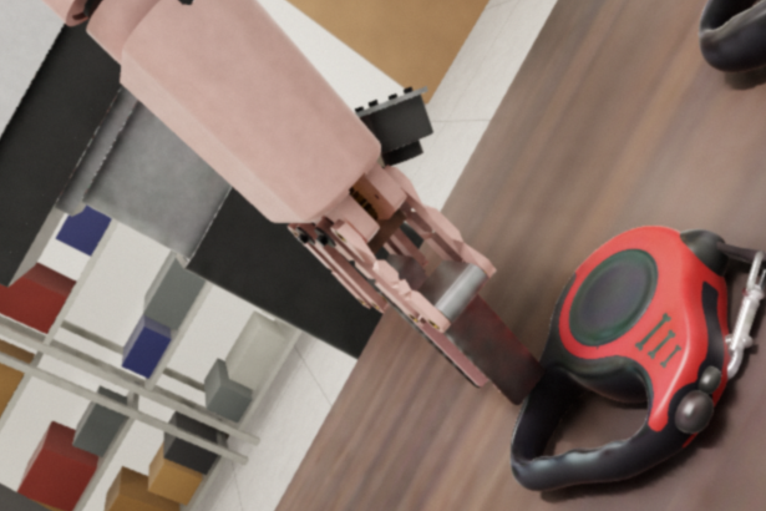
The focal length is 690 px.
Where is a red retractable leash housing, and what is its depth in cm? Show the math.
Position in the image: (669, 347)
Endpoints: (600, 482), (685, 230)
Size in the image = sqrt((685 - 600)**2 + (482 - 230)**2) = 266 px
Real size ~ 10.9 cm
Distance from the camera = focal length * real size / size in the image = 690 * 10.9 / 266 = 28.3 cm
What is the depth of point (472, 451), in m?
0.383
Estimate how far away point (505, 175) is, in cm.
51.0
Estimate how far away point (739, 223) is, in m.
0.299
